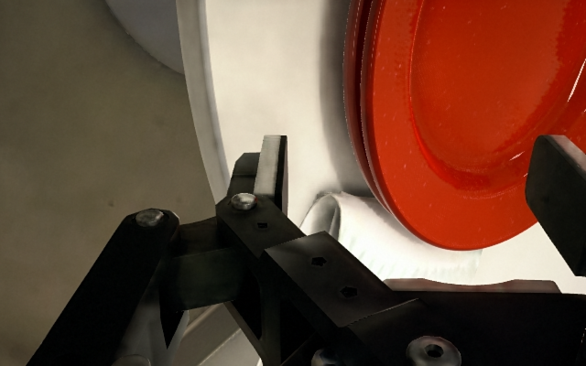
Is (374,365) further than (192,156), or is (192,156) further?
(192,156)

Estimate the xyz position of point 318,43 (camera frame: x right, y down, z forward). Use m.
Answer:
(0.012, -0.065, 0.267)

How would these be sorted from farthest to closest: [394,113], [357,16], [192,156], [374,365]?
[192,156] > [394,113] > [357,16] > [374,365]

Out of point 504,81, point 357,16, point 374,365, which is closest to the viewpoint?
point 374,365

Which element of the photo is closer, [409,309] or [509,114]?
[409,309]

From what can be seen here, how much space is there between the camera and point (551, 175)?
0.483 ft

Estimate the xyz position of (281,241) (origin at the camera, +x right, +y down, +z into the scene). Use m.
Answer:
(-0.002, 0.011, 0.107)

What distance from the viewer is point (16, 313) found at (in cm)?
102.9

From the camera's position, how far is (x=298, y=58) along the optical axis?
10.37 inches

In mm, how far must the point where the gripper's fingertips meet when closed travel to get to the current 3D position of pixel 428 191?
146

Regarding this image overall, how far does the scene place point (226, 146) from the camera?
0.260m

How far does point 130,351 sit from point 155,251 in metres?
0.020

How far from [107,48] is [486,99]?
0.757m

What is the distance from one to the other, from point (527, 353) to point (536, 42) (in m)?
0.294

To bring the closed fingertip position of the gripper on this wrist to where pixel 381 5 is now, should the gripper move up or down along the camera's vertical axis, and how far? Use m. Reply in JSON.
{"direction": "up", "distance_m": 0.065}

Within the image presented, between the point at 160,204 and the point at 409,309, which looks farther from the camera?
the point at 160,204

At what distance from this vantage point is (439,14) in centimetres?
28.8

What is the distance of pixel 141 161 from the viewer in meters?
1.054

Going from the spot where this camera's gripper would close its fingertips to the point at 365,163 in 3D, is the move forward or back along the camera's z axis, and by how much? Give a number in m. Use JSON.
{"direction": "forward", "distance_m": 0.111}

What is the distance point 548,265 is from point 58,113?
0.769m

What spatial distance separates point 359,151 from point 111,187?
0.845m

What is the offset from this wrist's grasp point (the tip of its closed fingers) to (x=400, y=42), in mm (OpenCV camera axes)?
(15, -55, 85)

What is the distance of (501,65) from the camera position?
0.326 meters

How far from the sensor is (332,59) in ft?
0.902

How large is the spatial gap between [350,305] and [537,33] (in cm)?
30.1

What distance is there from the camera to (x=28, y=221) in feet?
3.209

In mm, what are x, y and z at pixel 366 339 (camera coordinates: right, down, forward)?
(10, 20, 75)
